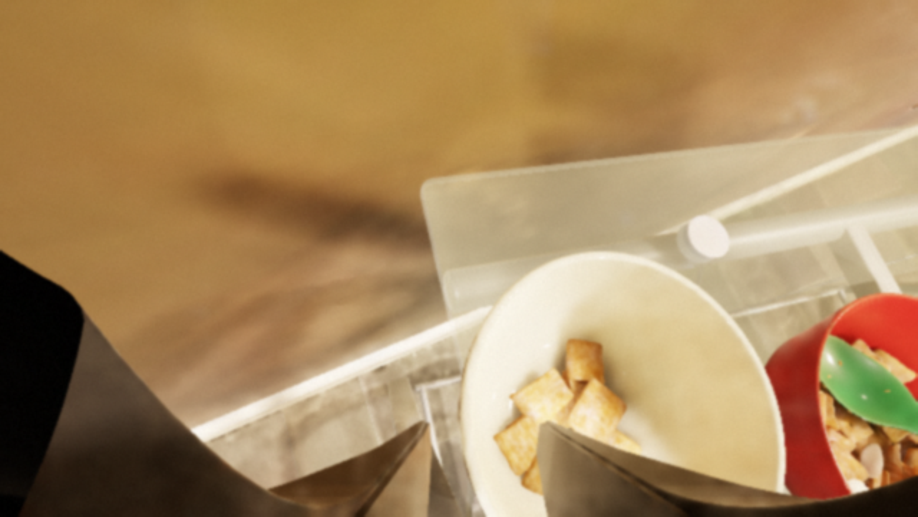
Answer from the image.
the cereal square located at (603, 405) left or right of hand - Right.
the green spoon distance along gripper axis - 3.3 in.
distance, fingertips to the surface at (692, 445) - 4.7 in.
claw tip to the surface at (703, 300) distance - 4.2 in.
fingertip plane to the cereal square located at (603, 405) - 2.4 in.
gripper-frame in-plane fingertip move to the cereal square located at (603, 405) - Right: 2.2 in, then down: 2.2 in.
